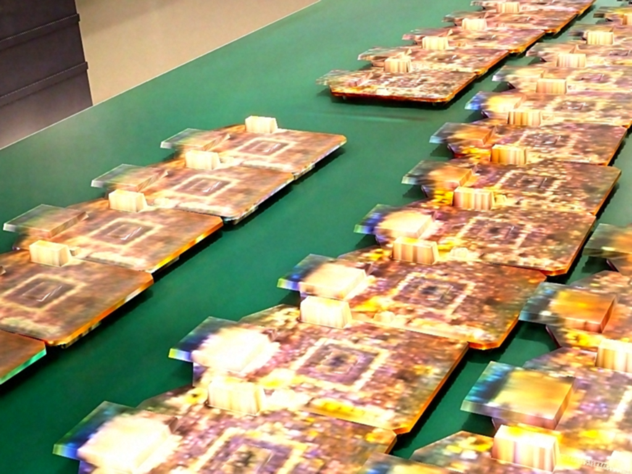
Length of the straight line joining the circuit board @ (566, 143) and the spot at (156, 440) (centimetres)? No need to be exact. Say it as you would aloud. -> twenty centimetres
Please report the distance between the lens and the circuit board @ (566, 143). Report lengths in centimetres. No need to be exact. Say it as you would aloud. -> thirty-five centimetres
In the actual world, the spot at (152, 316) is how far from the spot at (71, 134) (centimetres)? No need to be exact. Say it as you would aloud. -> seventeen centimetres
